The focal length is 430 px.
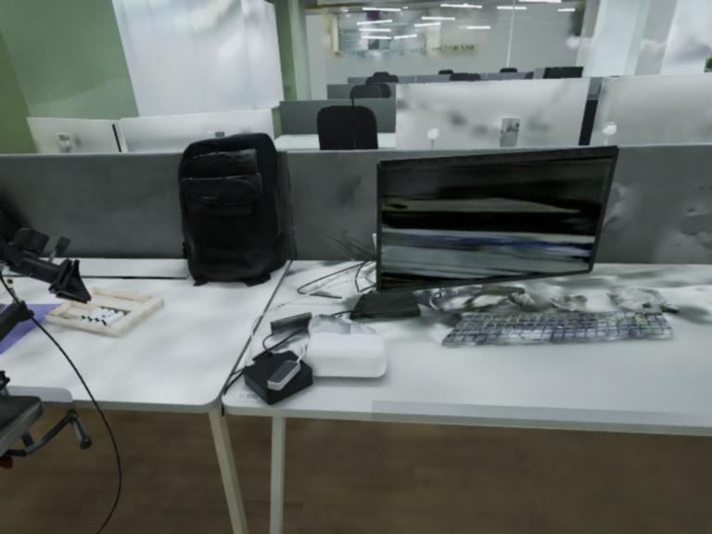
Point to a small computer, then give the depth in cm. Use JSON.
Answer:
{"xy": [255, 376], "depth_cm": 96.0}

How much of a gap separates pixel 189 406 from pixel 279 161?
0.87 metres

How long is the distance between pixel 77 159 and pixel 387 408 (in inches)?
56.16

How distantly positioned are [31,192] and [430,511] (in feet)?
6.12

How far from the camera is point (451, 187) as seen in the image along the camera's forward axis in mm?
1079

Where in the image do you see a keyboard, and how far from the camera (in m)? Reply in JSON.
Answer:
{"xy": [502, 326], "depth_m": 1.145}

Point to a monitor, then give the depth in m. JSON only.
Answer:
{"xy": [510, 208], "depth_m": 1.113}

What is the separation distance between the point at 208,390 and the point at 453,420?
55.2 cm

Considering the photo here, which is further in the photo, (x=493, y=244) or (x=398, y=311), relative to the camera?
(x=398, y=311)

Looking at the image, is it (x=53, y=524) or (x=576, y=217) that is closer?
(x=576, y=217)

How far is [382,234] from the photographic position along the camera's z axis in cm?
111.9

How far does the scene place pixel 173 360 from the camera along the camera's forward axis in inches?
42.89

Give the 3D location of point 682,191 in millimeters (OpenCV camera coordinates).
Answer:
(1076, -249, 1410)

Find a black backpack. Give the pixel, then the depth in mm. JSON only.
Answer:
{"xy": [250, 212], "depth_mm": 1394}

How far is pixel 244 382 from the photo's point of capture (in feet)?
3.30

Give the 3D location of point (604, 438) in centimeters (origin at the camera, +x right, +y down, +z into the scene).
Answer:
(99.5, 68.8, 171.2)

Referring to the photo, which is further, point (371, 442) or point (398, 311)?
point (371, 442)

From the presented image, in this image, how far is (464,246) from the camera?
115.1 centimetres

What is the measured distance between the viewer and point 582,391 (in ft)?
3.10

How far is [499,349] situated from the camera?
108.7 cm

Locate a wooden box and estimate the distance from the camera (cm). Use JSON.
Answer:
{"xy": [136, 306], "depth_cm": 133.8}

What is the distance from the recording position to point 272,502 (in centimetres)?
117.2
